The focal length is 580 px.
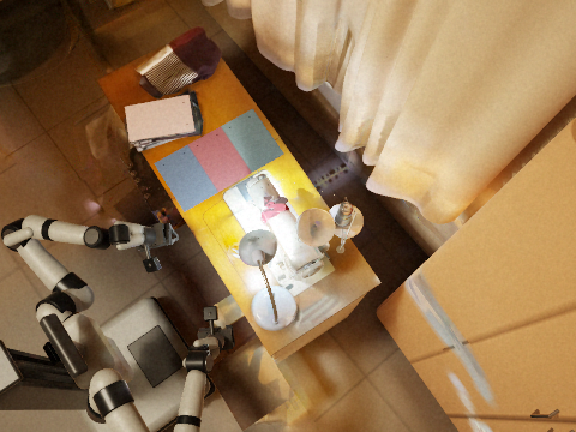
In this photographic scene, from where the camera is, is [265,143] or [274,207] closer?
[274,207]

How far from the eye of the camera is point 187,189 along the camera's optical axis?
1.952 meters

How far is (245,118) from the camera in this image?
2042 millimetres

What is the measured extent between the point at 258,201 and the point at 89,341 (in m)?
0.622

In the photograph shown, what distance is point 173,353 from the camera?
2313 mm

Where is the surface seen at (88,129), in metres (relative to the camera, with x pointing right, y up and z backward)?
(-0.801, 0.349, -2.322)

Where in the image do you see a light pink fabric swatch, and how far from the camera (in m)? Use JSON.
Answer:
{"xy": [178, 121], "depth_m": 2.002}

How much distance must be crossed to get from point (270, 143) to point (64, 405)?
1.068m

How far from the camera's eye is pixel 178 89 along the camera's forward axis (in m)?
2.061

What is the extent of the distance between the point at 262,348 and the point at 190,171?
28.40 inches

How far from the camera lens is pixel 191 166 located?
6.492 feet

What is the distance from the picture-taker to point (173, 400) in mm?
2264

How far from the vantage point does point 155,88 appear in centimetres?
206.3

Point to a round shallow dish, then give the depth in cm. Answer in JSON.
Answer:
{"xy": [312, 233], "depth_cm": 166.4}

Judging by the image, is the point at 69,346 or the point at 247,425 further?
the point at 247,425

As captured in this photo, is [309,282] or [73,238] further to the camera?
[309,282]

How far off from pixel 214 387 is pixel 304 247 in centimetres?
97.8

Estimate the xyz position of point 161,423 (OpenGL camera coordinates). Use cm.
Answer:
(-49.2, -80.3, -224.7)

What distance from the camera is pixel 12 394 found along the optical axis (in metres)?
1.361
